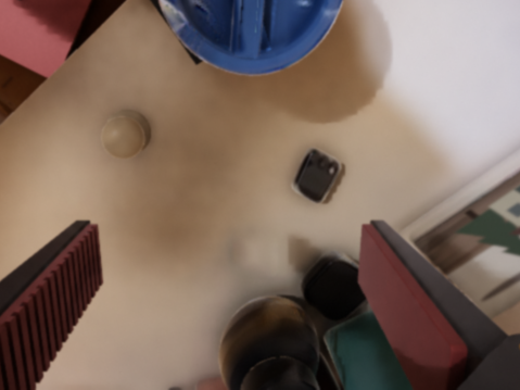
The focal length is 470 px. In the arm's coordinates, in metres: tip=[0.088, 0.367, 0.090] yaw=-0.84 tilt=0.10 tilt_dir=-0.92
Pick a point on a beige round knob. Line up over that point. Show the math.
Beige round knob: pixel (116, 136)
Spot straight below the gripper: (214, 152)
Offset right in the image ≈ -0.059 m
Offset up in the image ≈ 0.018 m
Image right, in the arm's axes = (cos(yaw), sin(yaw)) = (cos(-0.84), sin(-0.84)) = (0.667, -0.745)
Image up, in the arm's axes = (-sin(yaw), cos(yaw)) = (0.745, 0.667)
Move = offset right · image right + offset up · image up = -0.059 · (0.667, -0.745) + 0.018 · (0.745, 0.667) = (-0.026, 0.056) m
Target = tip + move = (0.088, 0.367) + (-0.026, 0.056) = (0.062, 0.423) m
Distance to move = √((-0.026)² + 0.056²) = 0.062 m
Lined up to begin with (within 0.02 m)? 0.062 ≥ 0.02, so no
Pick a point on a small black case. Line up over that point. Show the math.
Small black case: pixel (338, 287)
Spot straight below the gripper: (214, 152)
Offset right in the image ≈ 0.088 m
Offset up in the image ≈ -0.098 m
Image right, in the arm's axes = (cos(yaw), sin(yaw)) = (cos(-0.84), sin(-0.84)) = (0.667, -0.745)
Image up, in the arm's axes = (-sin(yaw), cos(yaw)) = (0.745, 0.667)
Move = offset right · image right + offset up · image up = 0.088 · (0.667, -0.745) + (-0.098) · (0.745, 0.667) = (-0.014, -0.131) m
Target = tip + move = (0.088, 0.367) + (-0.014, -0.131) = (0.074, 0.236) m
Distance to move = √((-0.014)² + (-0.131)²) = 0.132 m
Lined up to begin with (within 0.02 m)? 0.132 ≥ 0.02, so no
